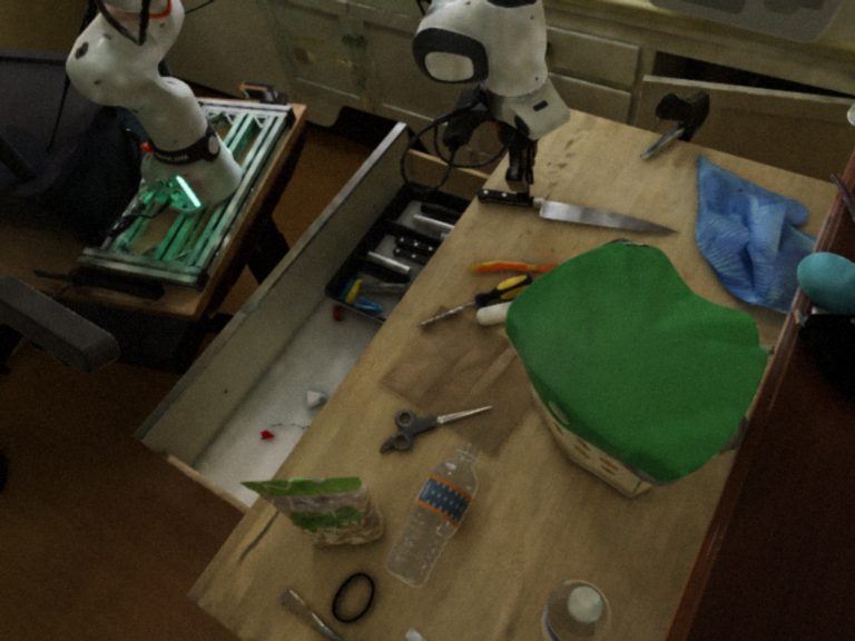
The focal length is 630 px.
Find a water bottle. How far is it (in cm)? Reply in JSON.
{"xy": [577, 620], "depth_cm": 57.1}
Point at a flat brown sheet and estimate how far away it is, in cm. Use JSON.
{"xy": [473, 356], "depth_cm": 95.5}
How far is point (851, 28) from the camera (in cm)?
125.6
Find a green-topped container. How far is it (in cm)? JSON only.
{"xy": [609, 326], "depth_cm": 69.0}
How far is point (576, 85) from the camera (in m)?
1.639
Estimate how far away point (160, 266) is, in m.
1.240
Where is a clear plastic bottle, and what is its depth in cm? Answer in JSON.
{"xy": [422, 536], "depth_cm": 77.0}
